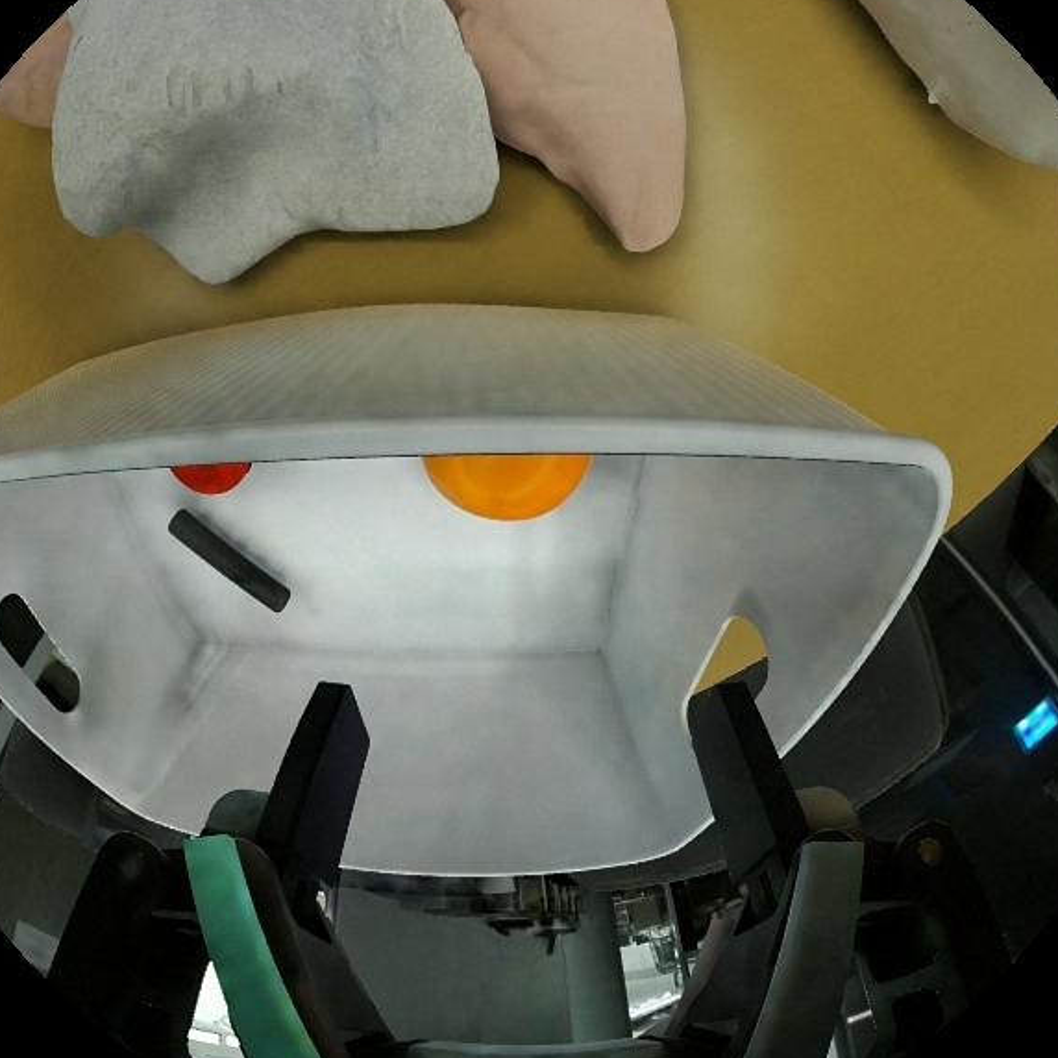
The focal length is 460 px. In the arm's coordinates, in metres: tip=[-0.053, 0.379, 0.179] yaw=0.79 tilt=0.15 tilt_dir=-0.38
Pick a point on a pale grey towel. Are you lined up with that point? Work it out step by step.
Pale grey towel: pixel (372, 106)
Spot straight below the gripper: (512, 468)
Gap right in the image ≈ -0.047 m
Gap up in the image ≈ 0.139 m
Image right, in the arm's axes = (cos(yaw), sin(yaw)) = (cos(0.79), sin(0.79)) = (0.704, 0.710)
Image up, in the arm's axes = (-sin(yaw), cos(yaw)) = (-0.710, 0.704)
Move = gap right · image right + gap up · image up = -0.047 · (0.704, 0.710) + 0.139 · (-0.710, 0.704) = (-0.132, 0.064) m
Goal = tip + move = (-0.053, 0.379) + (-0.132, 0.064) = (-0.185, 0.443) m
Distance to move = √((-0.132)² + 0.064²) = 0.147 m
Lined up (within 0.02 m)? 0.147 ≥ 0.02, so no
